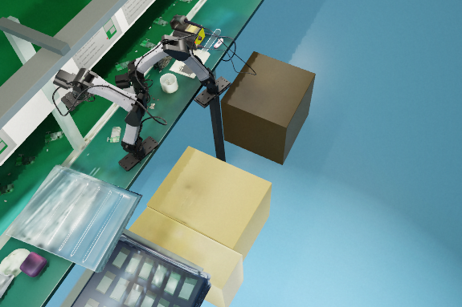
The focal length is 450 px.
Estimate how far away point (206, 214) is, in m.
2.34
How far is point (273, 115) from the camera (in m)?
2.71
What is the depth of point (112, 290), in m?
1.90
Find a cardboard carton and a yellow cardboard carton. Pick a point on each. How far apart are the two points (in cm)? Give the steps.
Cardboard carton: at (284, 104), depth ~ 276.0 cm
Yellow cardboard carton: at (209, 180), depth ~ 245.0 cm
Gap across the image ~ 59.4 cm
Depth gap = 276.0 - 245.0 = 31.0 cm
Total distance = sqrt(gap across the image**2 + depth gap**2) = sqrt(59.4**2 + 31.0**2) = 67.0 cm
